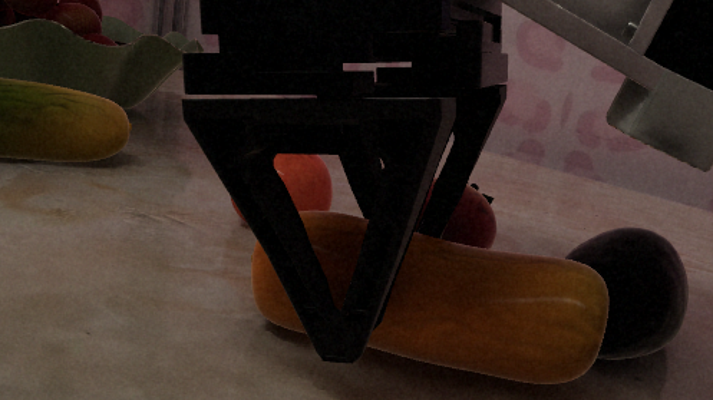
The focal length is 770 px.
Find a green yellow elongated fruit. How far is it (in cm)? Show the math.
Position in the image: (43, 116)
Endpoints: (0, 157), (5, 79)
Span in the image = √((5 - 0)² + (157 - 79)²) = 78 px
True span ≈ 4.2 cm
Depth = focal length · true span / span in the image = 770 · 4.2 / 78 = 41.5 cm
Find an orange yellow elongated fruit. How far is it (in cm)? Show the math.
Position in the image: (532, 307)
Endpoints: (479, 372), (503, 251)
Span in the image = √((503 - 479)² + (372 - 251)²) = 123 px
True span ≈ 4.1 cm
Depth = focal length · true span / span in the image = 770 · 4.1 / 123 = 25.7 cm
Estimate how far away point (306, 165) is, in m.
0.36
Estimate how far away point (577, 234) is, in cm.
49.3
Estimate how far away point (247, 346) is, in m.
0.25
